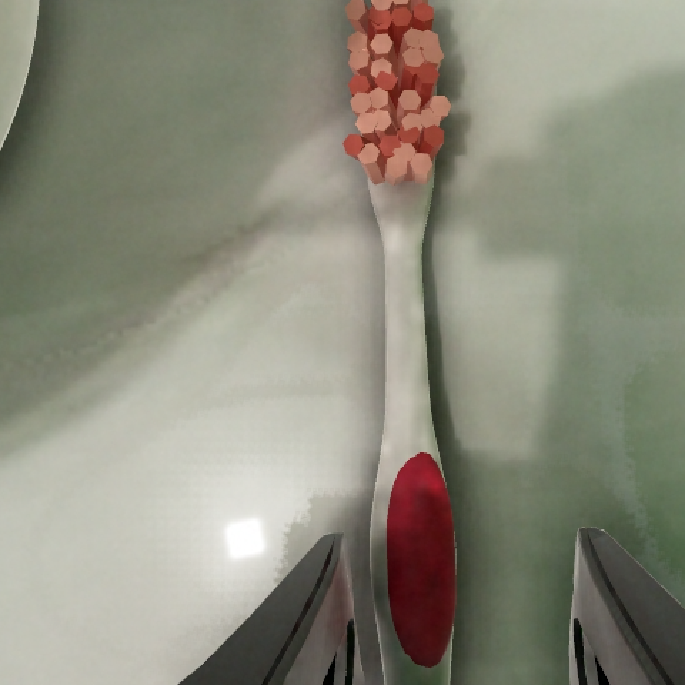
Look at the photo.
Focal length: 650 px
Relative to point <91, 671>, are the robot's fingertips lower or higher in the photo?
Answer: higher
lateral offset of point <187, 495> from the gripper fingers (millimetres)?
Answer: left 46
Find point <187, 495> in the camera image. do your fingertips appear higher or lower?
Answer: lower
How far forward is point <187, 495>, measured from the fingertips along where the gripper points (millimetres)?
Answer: 16
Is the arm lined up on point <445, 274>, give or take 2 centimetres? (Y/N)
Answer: N
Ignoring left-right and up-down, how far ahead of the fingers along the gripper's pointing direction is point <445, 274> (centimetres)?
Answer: 3.6
